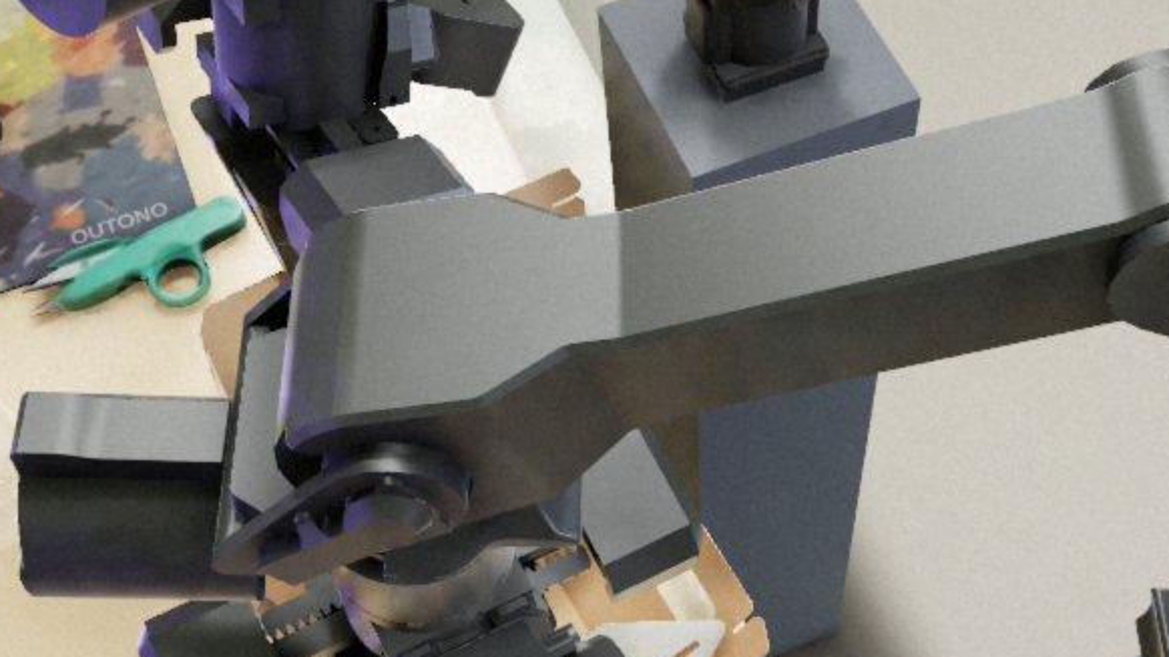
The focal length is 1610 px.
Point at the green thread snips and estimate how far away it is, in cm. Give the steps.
Location: (201, 230)
Edges: (28, 314), (212, 248)
Apparent size = √((212 - 28)² + (314 - 248)²) = 195 px
True size ≈ 9.9 cm
Depth = focal length × true size / apparent size = 1610 × 9.9 / 195 = 81.7 cm
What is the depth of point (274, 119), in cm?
57.1
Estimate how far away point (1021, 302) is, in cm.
34.5
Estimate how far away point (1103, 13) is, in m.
1.93
